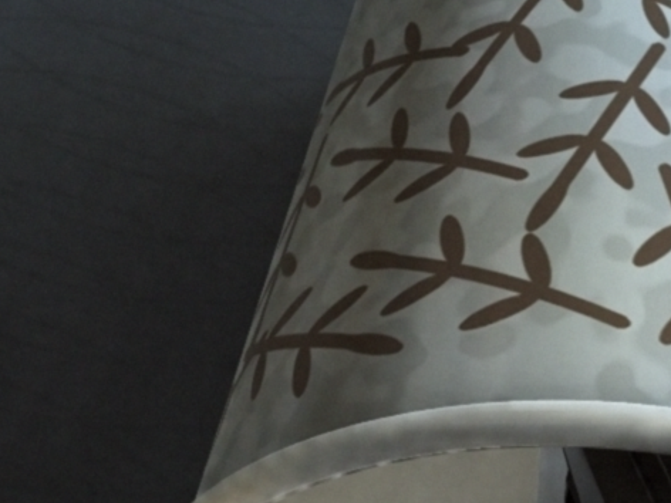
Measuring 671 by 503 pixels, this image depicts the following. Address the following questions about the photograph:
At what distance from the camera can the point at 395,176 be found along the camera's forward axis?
175 mm

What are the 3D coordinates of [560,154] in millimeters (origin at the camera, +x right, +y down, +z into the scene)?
(22, -9, 167)

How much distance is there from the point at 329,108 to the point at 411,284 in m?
0.048

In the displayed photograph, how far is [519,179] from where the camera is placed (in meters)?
0.165

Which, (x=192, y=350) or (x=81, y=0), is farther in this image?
(x=81, y=0)

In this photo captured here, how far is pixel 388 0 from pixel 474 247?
0.181ft

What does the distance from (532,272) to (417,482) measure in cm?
7.5

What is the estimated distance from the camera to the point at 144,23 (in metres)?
0.276

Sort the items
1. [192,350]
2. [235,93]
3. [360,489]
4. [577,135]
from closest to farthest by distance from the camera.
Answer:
1. [577,135]
2. [360,489]
3. [192,350]
4. [235,93]

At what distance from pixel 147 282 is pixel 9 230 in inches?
0.88

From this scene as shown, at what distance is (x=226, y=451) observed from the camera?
166 millimetres

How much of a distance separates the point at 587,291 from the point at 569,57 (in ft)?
0.116

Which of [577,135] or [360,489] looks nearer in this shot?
[577,135]

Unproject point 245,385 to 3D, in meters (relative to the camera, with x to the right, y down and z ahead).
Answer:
(-0.009, 0.013, 0.172)

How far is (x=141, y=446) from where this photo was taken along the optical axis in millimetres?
242

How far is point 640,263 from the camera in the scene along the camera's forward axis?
15.5 cm

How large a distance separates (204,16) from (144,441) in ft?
0.240

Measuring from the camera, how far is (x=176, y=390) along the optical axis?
0.246m

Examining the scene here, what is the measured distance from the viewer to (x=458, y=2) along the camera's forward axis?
0.193 metres

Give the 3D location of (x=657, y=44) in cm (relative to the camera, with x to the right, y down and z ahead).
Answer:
(3.3, -2.1, 18.0)

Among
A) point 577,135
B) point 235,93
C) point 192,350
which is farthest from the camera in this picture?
point 235,93

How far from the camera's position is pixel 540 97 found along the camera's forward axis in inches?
6.86
